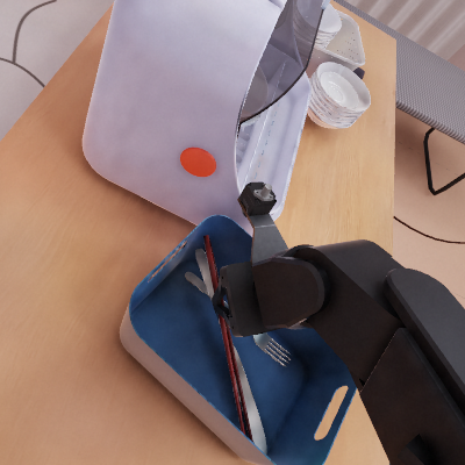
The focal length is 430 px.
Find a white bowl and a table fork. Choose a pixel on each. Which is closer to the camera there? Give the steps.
White bowl: at (336, 68), depth ≈ 79.1 cm
Table fork: at (265, 341), depth ≈ 55.0 cm
Compare the depths: 55.0 < 79.1
Answer: table fork
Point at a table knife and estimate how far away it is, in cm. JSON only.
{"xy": [252, 408], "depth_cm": 49.1}
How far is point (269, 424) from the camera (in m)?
0.502
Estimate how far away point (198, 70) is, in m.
0.389
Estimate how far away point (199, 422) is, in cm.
47.5
